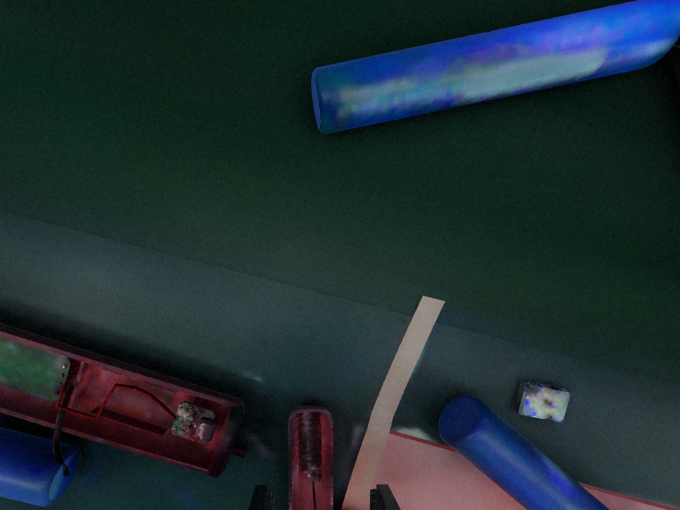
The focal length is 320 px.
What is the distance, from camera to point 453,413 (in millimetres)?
151

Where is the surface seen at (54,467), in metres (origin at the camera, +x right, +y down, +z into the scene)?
(-0.126, 0.093, 0.115)

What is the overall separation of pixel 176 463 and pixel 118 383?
0.154ft

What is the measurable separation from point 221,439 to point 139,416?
0.05m

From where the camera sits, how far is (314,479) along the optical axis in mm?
151

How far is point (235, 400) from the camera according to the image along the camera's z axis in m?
0.13

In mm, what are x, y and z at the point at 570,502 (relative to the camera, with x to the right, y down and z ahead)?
(94, 106, 143)

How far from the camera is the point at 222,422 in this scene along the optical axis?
14.3cm

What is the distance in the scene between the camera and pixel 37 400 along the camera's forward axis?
0.12m

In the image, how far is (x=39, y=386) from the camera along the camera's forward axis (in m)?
0.12

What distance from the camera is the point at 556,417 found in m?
0.17

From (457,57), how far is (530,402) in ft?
0.51

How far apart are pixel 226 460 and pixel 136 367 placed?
0.187ft

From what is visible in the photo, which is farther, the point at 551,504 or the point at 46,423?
the point at 551,504

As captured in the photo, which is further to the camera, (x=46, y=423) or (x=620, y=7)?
(x=620, y=7)

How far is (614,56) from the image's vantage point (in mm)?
150

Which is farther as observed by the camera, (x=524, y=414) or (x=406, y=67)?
(x=524, y=414)
